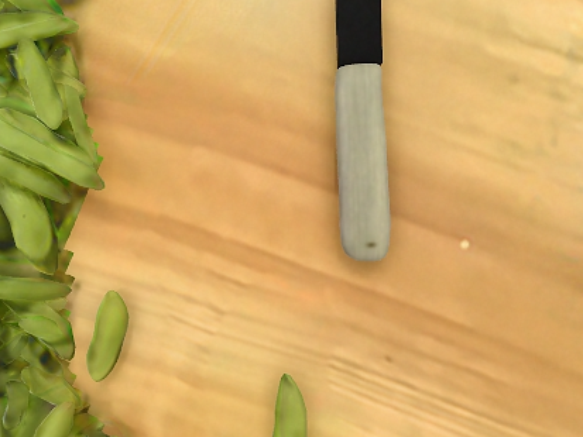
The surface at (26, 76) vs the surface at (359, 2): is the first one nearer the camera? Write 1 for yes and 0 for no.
1
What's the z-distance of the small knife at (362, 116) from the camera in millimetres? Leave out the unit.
158
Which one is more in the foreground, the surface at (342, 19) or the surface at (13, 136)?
surface at (13, 136)
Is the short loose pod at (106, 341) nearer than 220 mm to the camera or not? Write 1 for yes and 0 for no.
1
